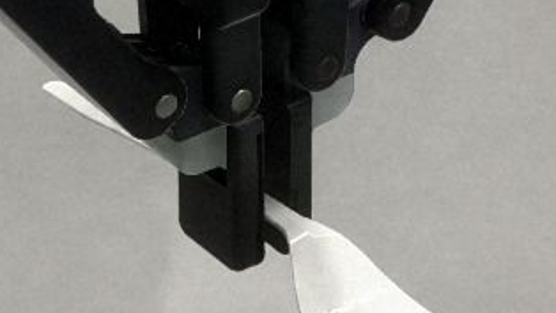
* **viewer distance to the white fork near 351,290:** 52.5 cm
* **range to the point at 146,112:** 49.4 cm
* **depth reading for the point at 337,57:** 52.0 cm
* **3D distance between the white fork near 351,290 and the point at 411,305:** 1.2 cm
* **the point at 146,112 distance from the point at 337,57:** 4.6 cm
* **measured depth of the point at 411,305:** 52.5 cm
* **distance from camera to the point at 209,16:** 49.4 cm
